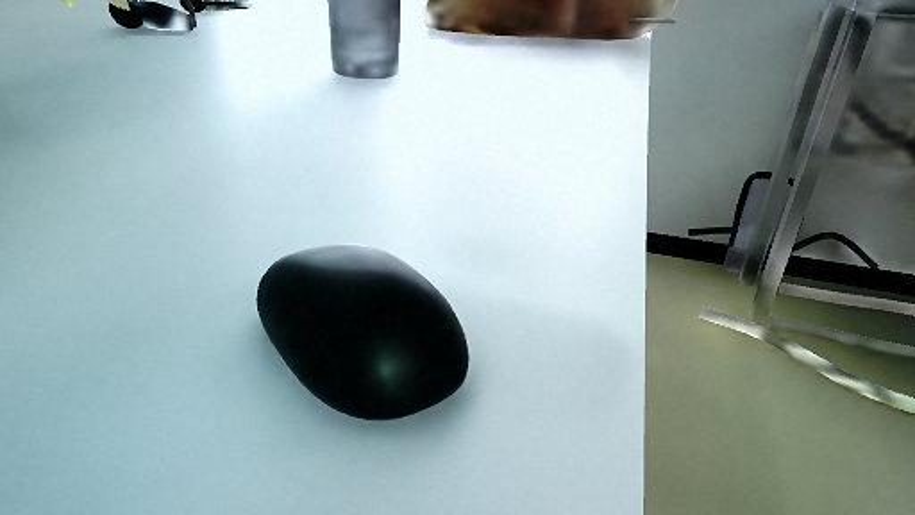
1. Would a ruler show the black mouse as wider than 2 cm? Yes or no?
yes
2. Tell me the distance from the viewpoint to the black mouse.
19.2 cm
